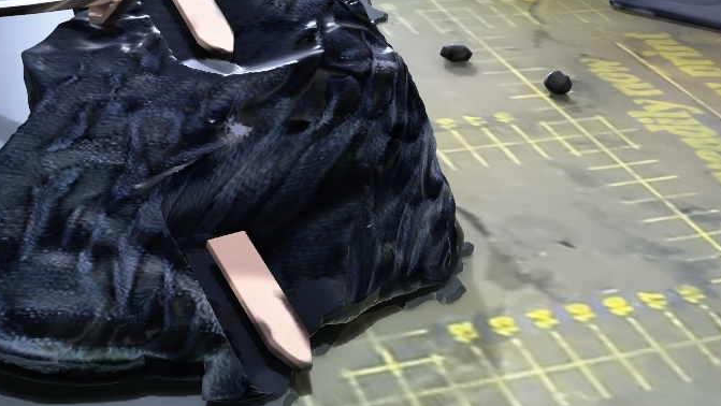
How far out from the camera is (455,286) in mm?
263

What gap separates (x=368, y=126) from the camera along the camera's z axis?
0.248 meters

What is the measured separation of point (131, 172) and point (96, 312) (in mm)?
37

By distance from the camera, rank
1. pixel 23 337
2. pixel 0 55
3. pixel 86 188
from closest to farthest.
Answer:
1. pixel 23 337
2. pixel 86 188
3. pixel 0 55

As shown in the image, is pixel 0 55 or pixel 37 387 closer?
pixel 37 387

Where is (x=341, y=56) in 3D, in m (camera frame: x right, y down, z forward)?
(-0.004, -0.034, 0.256)

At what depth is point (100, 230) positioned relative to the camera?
9.03 inches

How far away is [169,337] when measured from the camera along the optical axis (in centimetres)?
21.7

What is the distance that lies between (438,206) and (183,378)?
77 mm

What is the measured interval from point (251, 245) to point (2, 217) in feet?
0.173

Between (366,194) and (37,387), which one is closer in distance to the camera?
(37,387)

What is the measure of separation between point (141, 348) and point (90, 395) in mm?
17

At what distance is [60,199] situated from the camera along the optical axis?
23.6 centimetres

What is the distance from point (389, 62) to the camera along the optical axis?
0.255m

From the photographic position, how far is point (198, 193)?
248mm

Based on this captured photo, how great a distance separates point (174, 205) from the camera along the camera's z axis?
0.244 m

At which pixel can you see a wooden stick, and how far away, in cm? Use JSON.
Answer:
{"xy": [289, 329], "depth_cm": 22.9}

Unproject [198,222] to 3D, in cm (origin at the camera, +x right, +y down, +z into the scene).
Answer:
(-3.7, 0.4, 25.1)
